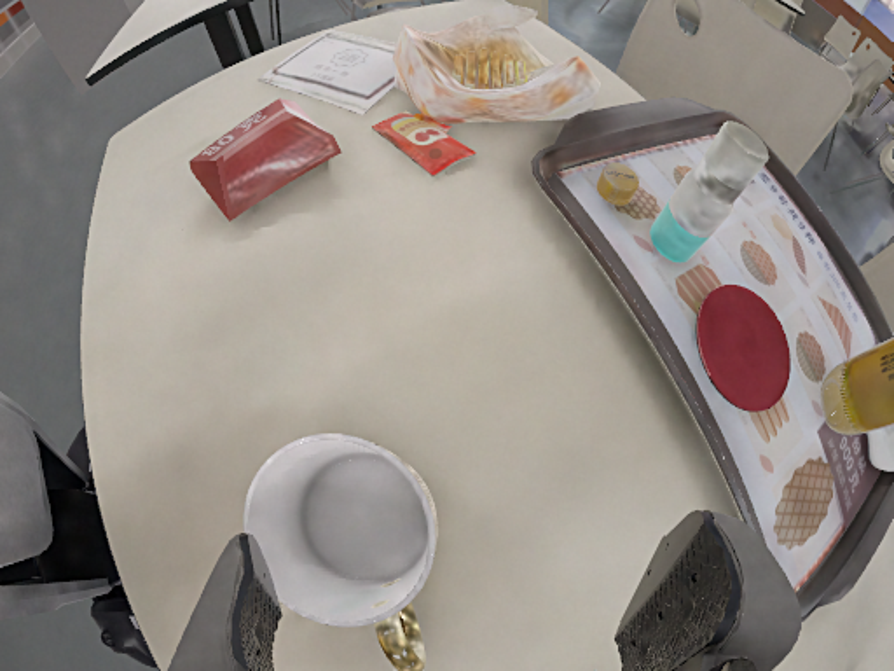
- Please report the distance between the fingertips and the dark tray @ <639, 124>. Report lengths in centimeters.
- 32.8 cm
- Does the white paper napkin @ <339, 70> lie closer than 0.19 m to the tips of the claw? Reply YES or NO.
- NO
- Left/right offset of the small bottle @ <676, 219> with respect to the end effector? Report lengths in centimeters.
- 13.9 cm to the right
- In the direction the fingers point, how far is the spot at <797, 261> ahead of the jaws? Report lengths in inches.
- 7.0 in
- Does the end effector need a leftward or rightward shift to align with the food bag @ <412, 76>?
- left
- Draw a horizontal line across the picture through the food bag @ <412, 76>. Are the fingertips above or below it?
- below
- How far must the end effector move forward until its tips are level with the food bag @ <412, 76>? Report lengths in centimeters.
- 25.7 cm
